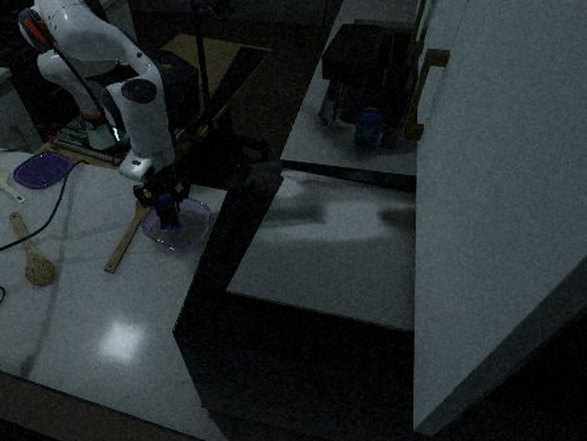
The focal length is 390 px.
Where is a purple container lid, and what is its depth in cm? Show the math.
Location: (32, 178)
Edges: (21, 185), (65, 155)
Size in pixels = sqrt((65 - 21)**2 + (185 - 155)**2) = 53 px
Actual size ~ 16.9 cm
Depth = focal length * actual size / size in pixels = 390 * 16.9 / 53 = 124.4 cm
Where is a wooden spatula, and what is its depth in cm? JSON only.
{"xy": [124, 245], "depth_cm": 101.5}
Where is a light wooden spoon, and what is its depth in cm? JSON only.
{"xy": [40, 259], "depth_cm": 99.2}
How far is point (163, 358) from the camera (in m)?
0.811
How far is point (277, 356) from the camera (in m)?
0.477
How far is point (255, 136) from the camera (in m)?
2.871
